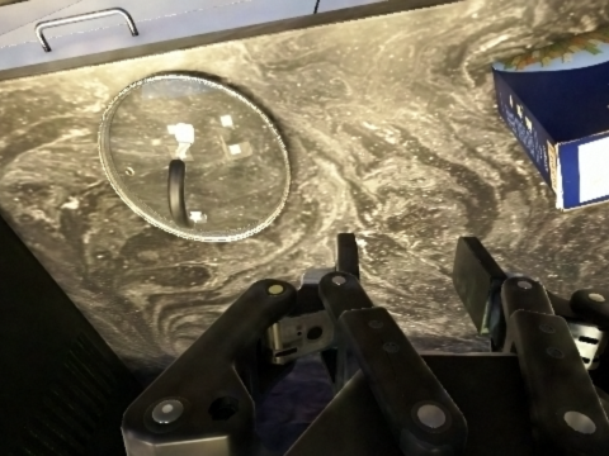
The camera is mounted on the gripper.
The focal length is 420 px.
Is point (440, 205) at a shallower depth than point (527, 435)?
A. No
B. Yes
A
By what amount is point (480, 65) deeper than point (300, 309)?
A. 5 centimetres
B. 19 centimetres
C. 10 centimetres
B
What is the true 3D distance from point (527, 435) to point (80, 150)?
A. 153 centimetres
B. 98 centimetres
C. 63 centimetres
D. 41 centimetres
D
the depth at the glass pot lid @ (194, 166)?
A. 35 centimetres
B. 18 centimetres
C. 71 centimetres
A
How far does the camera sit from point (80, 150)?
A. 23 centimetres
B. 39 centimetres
B
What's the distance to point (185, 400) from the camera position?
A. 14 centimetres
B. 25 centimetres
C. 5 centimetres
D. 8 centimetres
D
